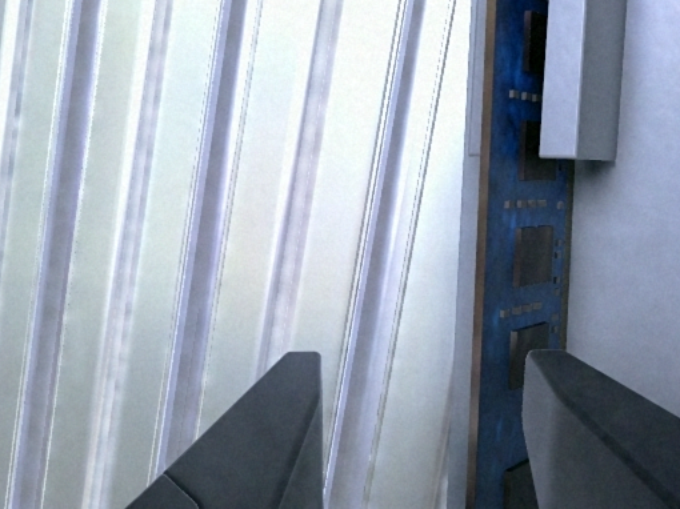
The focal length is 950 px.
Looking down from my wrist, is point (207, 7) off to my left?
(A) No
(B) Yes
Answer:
(B)
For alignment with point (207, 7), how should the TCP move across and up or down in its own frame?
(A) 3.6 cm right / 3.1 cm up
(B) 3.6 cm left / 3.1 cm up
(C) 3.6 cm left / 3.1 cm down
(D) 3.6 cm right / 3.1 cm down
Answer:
(B)
